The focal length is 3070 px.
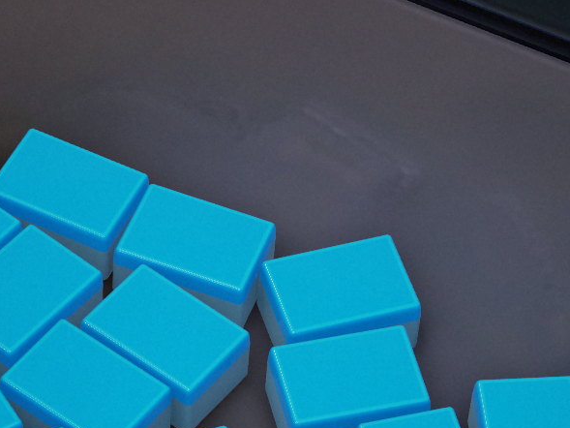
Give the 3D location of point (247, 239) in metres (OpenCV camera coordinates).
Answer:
(-0.014, 0.009, 1.126)

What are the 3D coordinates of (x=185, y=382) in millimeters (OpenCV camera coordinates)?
(-35, 60, 1084)

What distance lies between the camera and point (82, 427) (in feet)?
3.508

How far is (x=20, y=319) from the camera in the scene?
1097 mm

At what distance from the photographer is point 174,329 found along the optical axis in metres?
1.098

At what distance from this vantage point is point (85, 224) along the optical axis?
112.7 cm

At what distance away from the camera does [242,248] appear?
112.4 centimetres

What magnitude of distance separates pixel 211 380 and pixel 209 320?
2.4 cm

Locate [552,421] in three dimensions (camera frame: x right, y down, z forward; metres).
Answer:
(0.094, 0.073, 1.082)

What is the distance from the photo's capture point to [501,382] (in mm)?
1092

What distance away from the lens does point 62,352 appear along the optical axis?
1089mm

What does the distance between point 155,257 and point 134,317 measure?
2.9 cm

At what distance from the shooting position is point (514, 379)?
1094 mm

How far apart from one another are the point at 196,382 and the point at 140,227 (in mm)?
73

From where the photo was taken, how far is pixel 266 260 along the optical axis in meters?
1.121

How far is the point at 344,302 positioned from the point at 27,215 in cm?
12.3

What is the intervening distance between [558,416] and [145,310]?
0.152 metres

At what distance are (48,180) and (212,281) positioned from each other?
2.98 inches
